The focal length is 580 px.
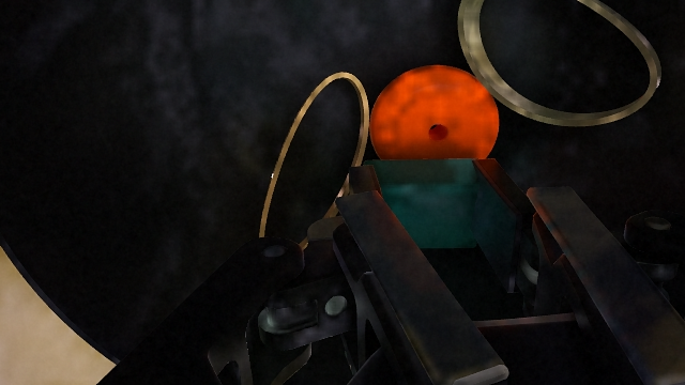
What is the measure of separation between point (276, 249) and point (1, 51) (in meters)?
0.07

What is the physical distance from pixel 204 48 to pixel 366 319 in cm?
10.1

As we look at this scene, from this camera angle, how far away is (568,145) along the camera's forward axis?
17.8 centimetres

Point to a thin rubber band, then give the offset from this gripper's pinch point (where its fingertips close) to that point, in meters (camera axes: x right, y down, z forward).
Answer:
(364, 118), offset (-0.017, -0.022, -0.001)

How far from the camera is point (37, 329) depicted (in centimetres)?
20.7

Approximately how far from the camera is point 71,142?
0.456 ft

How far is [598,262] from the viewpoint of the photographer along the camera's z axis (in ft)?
0.31

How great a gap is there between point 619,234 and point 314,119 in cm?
9.1

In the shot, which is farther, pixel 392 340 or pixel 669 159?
pixel 669 159

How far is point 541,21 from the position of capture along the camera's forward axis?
0.554 feet

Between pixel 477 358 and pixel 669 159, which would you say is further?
pixel 669 159

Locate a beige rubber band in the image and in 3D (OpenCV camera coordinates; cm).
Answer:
(468,37), at (3.5, -4.3, 16.1)

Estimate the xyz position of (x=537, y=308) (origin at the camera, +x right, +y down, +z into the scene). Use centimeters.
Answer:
(4.1, 2.4, 12.1)

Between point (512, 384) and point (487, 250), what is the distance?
0.07 m

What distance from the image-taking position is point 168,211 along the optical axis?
16.4 centimetres

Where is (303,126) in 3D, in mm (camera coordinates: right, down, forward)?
(-12, -20, 178)

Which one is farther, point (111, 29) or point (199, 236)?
point (199, 236)

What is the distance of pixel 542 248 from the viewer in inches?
4.63

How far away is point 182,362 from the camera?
0.09m
